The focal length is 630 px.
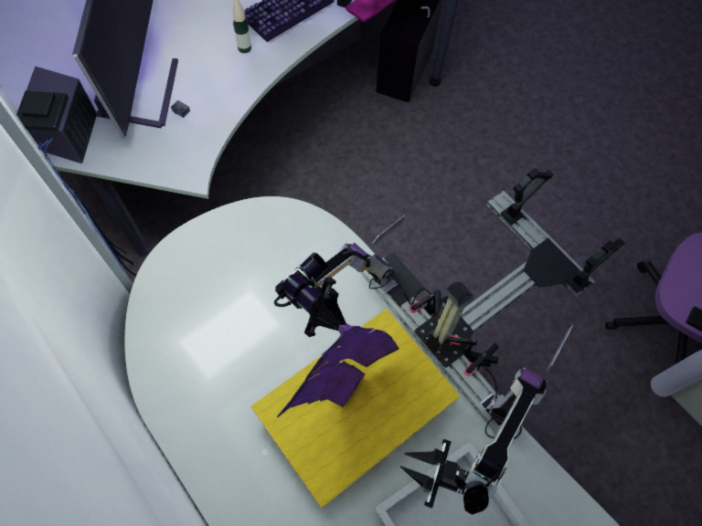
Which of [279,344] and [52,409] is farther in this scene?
[279,344]

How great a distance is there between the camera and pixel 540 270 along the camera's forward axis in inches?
85.84

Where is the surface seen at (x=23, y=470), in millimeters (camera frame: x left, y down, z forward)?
(400, 254, 768)

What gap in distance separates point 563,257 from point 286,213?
3.279 feet

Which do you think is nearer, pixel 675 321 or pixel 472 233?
pixel 675 321

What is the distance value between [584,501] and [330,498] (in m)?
0.77

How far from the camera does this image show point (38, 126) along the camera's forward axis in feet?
7.15

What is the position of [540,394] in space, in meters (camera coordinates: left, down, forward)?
(-0.477, 0.330, 1.585)

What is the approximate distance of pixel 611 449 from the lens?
269.1 centimetres

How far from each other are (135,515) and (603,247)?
4.906 ft

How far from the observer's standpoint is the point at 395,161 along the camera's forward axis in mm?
3313

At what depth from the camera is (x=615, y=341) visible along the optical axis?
9.522 ft

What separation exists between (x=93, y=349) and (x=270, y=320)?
0.56 meters

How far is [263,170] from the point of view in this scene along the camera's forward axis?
3271 millimetres

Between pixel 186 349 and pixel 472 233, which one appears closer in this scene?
pixel 186 349

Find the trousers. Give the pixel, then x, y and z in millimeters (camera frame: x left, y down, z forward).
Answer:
(360, 343), at (-25, 215, 1670)

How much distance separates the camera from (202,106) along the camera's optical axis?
99.25 inches

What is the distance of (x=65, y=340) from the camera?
161.2 centimetres
